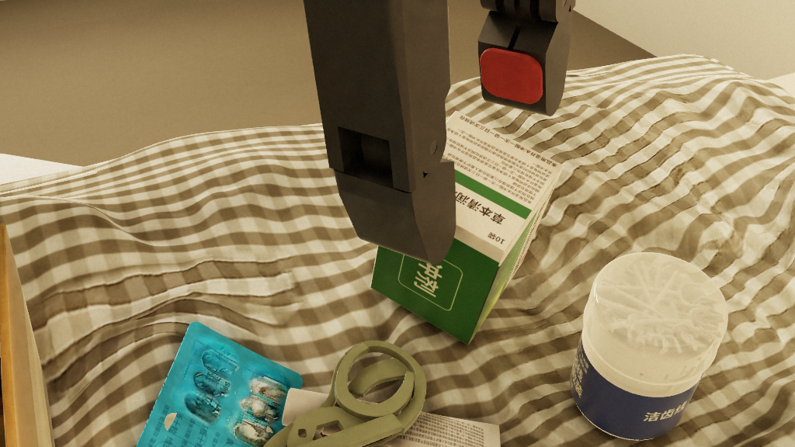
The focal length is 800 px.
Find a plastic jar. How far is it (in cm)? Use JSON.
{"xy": [620, 351], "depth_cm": 36.2}
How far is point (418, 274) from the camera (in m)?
0.428
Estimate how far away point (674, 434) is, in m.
0.412
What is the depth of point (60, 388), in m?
0.421
